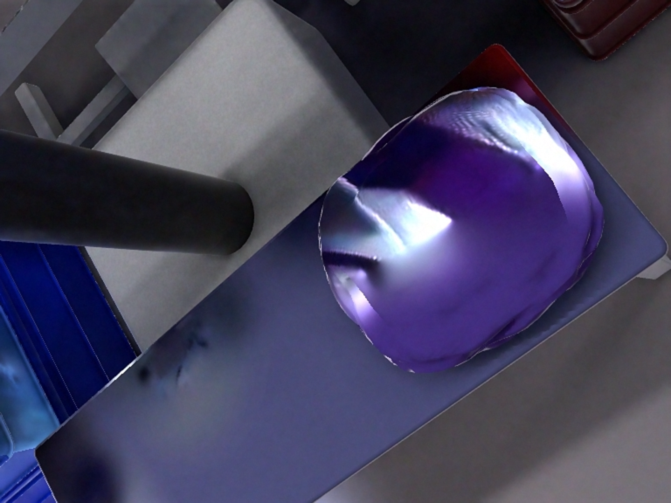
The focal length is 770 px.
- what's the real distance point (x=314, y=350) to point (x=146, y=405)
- 30.7cm
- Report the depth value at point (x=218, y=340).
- 113.1cm
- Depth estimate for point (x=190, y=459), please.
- 114.4cm
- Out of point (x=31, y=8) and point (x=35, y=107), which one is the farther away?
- point (x=35, y=107)
